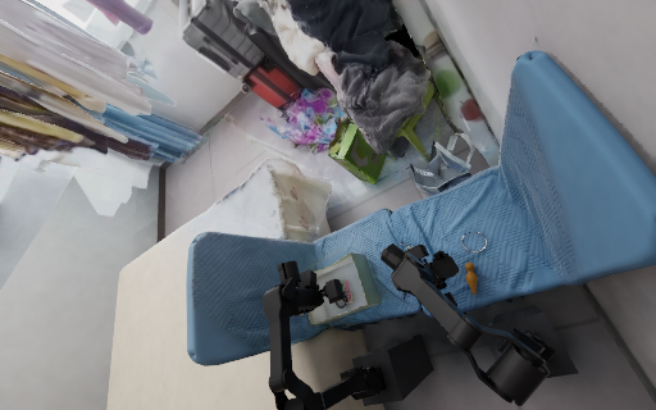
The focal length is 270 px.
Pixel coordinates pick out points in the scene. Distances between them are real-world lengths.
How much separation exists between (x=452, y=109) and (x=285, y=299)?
0.93 meters

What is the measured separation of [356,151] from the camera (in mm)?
1313

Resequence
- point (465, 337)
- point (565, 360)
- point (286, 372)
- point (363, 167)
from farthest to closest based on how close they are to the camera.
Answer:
point (363, 167)
point (565, 360)
point (286, 372)
point (465, 337)

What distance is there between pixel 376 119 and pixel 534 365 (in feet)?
2.81

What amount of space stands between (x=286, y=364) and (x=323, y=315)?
446mm

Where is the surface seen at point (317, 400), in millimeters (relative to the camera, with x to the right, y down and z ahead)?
(-24, 431, 600)

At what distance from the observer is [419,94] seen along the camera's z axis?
3.080ft

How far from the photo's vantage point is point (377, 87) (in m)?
1.00

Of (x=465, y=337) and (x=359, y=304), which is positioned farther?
(x=359, y=304)

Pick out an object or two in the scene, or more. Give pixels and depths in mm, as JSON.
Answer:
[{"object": "grey blanket", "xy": [392, 92], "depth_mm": 970}]

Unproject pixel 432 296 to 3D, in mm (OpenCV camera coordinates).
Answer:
(202, 178, 527)

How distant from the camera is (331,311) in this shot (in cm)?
105.4

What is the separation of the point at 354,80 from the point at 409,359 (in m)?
1.08

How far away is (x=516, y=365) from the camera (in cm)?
40.5

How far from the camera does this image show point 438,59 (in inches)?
40.01

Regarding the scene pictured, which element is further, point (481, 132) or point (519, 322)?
point (481, 132)

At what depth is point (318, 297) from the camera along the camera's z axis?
0.81 meters

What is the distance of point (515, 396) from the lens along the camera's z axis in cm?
39.9
